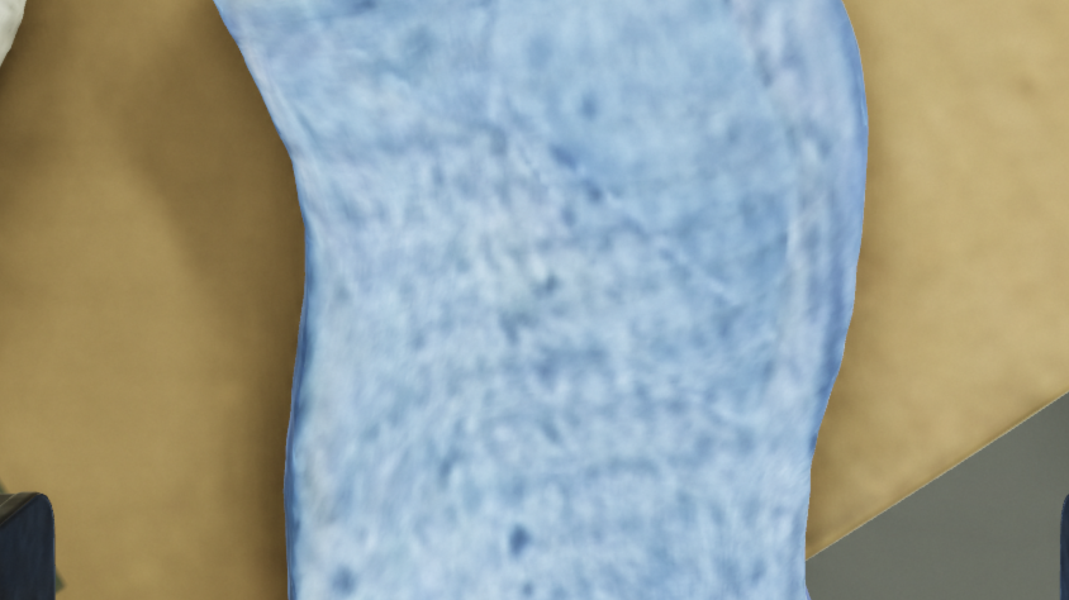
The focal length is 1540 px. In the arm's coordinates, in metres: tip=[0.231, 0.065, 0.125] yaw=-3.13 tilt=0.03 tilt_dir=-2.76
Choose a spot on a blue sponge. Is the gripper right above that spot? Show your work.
Blue sponge: at (551, 353)
Spot straight below the gripper: (558, 472)
Offset right in the image: about -0.001 m
Offset up in the image: about 0.013 m
Image right, in the arm's axes = (cos(yaw), sin(yaw)) = (cos(-3.13), sin(-3.13)) = (-1.000, -0.012)
Image up, in the arm's axes = (-sin(yaw), cos(yaw)) = (0.012, -1.000)
Move = offset right * image right + offset up * image up = -0.001 * (-1.000, -0.012) + 0.013 * (0.012, -1.000) = (0.001, -0.013) m
Target = tip + move = (0.231, 0.065) + (0.001, -0.013) = (0.232, 0.052) m
Length of the move = sqrt(0.001^2 + (-0.013)^2) = 0.013 m
Lined up (within 0.02 m)? 0.013 < 0.02, so yes
